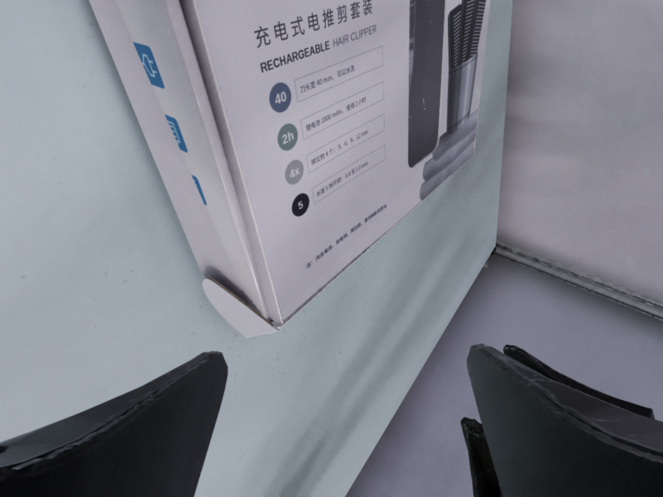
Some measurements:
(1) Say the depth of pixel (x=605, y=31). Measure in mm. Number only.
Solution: 488
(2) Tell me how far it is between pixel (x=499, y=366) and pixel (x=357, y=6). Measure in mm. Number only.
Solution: 185
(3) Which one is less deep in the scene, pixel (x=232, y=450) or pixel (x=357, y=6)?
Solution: pixel (x=357, y=6)
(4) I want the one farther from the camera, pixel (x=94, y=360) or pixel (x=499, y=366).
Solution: pixel (x=94, y=360)
